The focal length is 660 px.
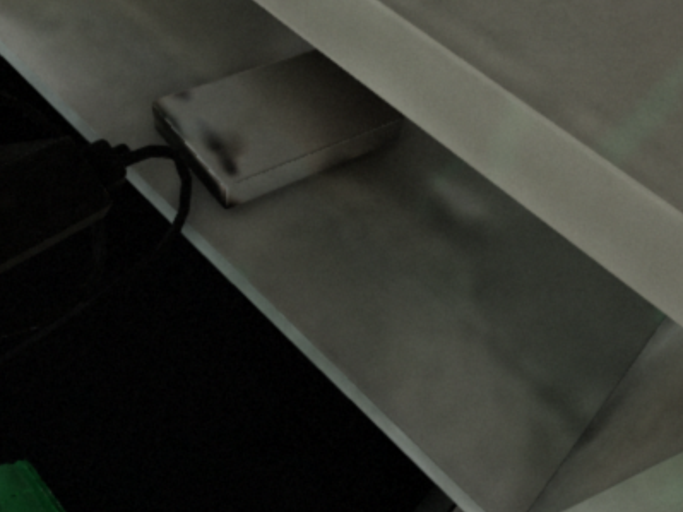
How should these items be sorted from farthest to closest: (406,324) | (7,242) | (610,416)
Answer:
(406,324)
(610,416)
(7,242)

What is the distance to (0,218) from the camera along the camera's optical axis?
0.832ft

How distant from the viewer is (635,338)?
353mm

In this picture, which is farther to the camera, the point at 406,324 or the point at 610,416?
the point at 406,324

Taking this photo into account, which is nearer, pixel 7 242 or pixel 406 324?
pixel 7 242

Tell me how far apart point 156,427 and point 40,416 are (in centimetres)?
8.8

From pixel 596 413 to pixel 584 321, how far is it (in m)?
0.050

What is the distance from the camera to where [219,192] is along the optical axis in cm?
34.9

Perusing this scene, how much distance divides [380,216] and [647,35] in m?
0.220

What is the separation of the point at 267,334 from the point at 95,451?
0.526 ft

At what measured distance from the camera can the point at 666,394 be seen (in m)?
0.237

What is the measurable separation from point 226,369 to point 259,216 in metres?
0.235

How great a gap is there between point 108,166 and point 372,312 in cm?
14.6

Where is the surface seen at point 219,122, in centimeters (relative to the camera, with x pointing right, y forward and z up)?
(-6.8, 36.1, 7.5)

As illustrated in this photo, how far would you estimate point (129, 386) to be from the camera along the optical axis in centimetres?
54.1

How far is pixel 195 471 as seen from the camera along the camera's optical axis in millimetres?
517

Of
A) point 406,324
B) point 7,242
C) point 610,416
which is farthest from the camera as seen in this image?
point 406,324

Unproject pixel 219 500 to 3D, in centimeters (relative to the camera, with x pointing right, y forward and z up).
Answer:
(-9.1, 50.9, -18.1)

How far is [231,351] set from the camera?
1.860ft

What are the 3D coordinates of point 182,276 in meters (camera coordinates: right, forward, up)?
(-0.143, 0.594, -0.017)

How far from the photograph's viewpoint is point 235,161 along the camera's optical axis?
1.144ft

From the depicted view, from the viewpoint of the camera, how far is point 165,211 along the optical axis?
367 mm
